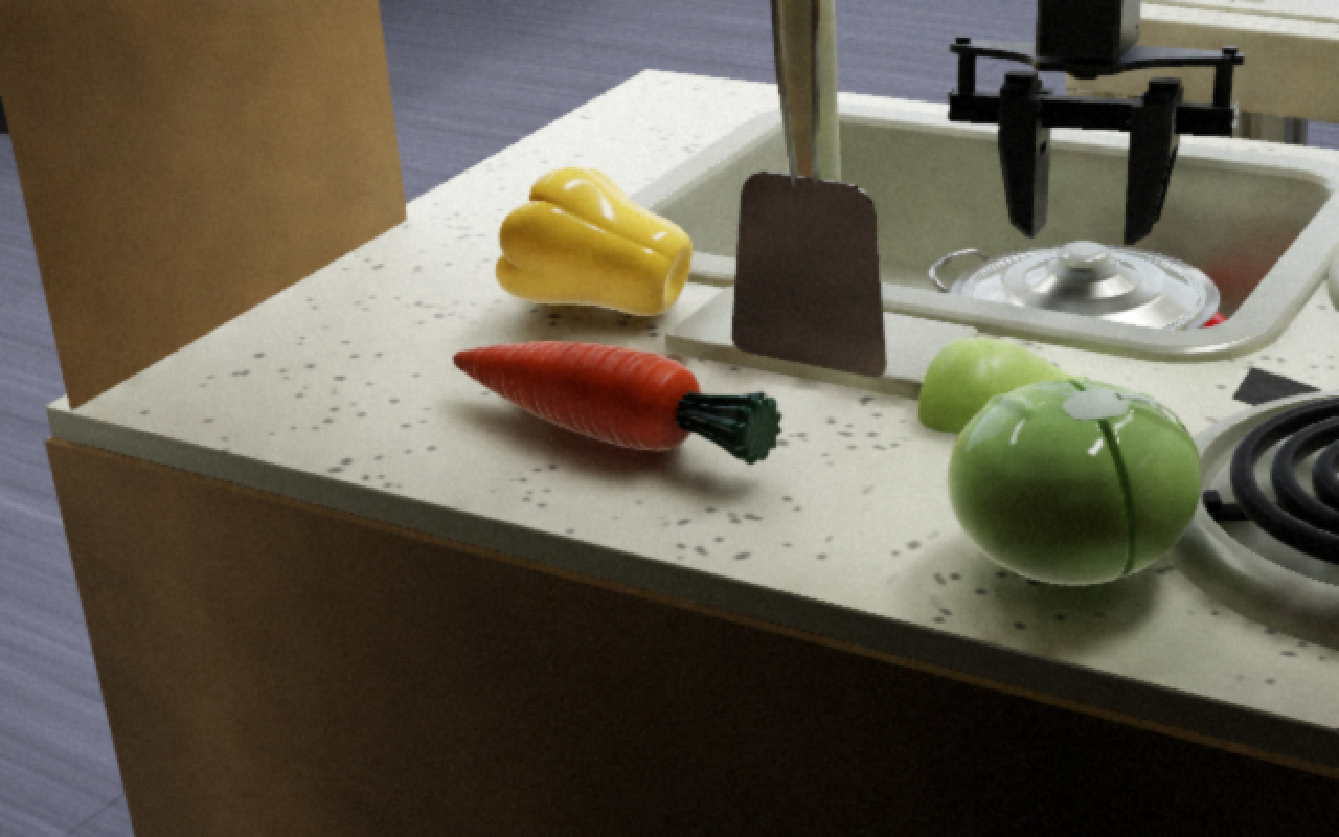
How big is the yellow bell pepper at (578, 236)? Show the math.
Real size ≈ 6.7 cm
Opposite edges: (500, 227), (692, 251)
Size in the image = sqrt((692 - 500)^2 + (251 - 227)^2) = 193 px
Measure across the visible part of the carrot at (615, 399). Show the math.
Real size ≈ 2.9 cm
Opposite edges: (605, 441), (628, 349)
Size in the image = sqrt((628 - 605)^2 + (441 - 349)^2) = 95 px
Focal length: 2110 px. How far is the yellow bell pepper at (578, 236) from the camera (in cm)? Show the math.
Distance from the camera = focal length * real size / size in the image = 2110 * 6.7 / 193 = 73.2 cm
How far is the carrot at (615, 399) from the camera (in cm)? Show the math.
Distance from the camera = focal length * real size / size in the image = 2110 * 2.9 / 95 = 64.4 cm
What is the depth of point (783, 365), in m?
0.69
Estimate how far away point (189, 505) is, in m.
0.69
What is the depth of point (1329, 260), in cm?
73.6
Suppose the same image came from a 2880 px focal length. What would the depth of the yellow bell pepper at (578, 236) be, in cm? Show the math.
Distance from the camera = focal length * real size / size in the image = 2880 * 6.7 / 193 = 100.0 cm
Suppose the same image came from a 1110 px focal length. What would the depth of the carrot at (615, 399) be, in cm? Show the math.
Distance from the camera = focal length * real size / size in the image = 1110 * 2.9 / 95 = 33.9 cm
